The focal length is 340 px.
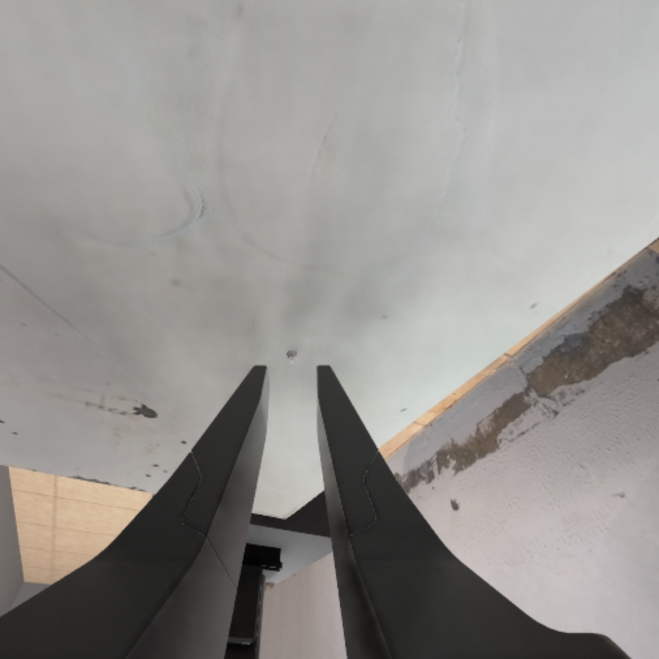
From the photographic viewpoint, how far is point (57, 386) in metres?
0.121

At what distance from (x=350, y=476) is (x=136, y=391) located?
0.318ft

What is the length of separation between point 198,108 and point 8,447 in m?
0.177

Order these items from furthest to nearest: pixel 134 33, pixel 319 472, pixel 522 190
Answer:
pixel 319 472, pixel 522 190, pixel 134 33

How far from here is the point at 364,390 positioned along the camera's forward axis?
130 millimetres

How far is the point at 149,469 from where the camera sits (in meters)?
0.166

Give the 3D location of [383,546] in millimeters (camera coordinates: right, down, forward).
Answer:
(9, 36, 57)

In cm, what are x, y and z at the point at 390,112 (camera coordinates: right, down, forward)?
(1.2, -4.5, 7.0)

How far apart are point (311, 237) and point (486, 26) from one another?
52mm

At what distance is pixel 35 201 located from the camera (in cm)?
7.7

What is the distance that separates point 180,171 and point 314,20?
0.040 m

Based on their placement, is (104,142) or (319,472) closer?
(104,142)

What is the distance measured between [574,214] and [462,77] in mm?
45

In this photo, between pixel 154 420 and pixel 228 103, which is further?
pixel 154 420

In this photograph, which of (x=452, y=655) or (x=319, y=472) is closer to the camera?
(x=452, y=655)

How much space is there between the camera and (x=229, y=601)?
2.98 inches

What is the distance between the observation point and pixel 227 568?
0.071 m

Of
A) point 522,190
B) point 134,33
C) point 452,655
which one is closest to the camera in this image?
point 452,655

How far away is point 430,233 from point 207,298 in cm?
6.5

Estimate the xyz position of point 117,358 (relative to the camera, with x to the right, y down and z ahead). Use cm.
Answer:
(-7.4, 1.0, 11.3)

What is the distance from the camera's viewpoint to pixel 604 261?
97 mm

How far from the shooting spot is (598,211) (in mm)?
87

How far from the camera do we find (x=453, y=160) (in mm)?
77
